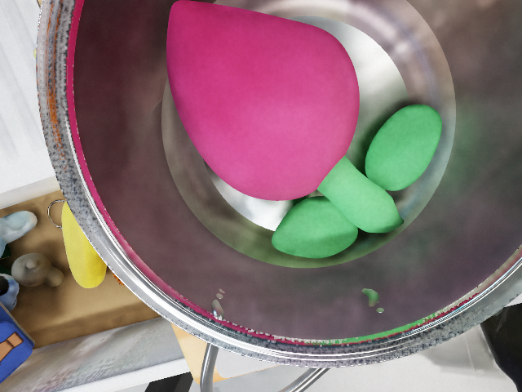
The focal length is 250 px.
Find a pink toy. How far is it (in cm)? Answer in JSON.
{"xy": [260, 73], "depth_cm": 7.4}
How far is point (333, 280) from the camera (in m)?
0.097
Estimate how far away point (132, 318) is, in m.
0.262
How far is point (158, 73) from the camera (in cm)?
9.2
